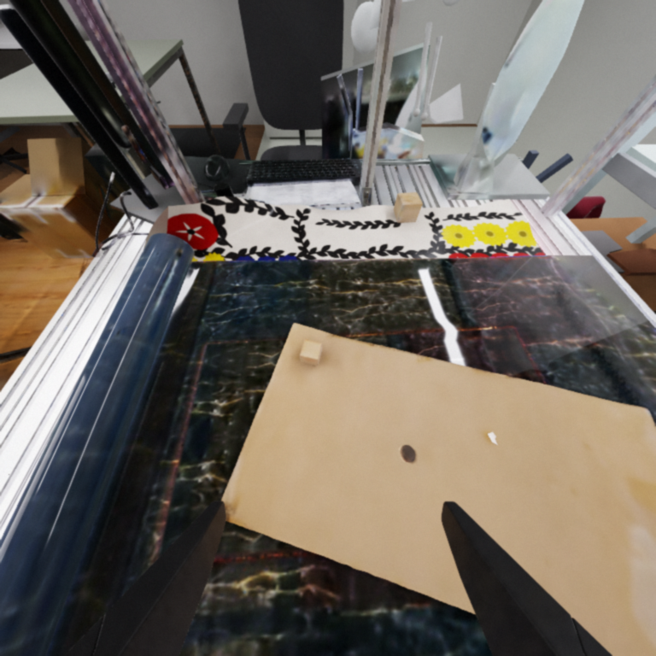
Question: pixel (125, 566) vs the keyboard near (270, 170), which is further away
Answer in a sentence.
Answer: Of pixel (125, 566) and the keyboard near (270, 170), the one sitting further away is the keyboard near (270, 170).

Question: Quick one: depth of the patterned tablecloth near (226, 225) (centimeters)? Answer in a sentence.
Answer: The camera sees the patterned tablecloth near (226, 225) at a depth of 49.1 cm.

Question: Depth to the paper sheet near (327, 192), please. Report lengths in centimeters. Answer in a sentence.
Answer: In camera coordinates, the paper sheet near (327, 192) has a depth of 61.2 cm.

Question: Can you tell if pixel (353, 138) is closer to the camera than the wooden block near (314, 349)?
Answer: no

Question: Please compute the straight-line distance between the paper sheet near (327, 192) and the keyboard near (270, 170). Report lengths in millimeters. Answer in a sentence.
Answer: The straight-line distance between the paper sheet near (327, 192) and the keyboard near (270, 170) is 199 mm.

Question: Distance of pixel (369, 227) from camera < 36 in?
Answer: yes

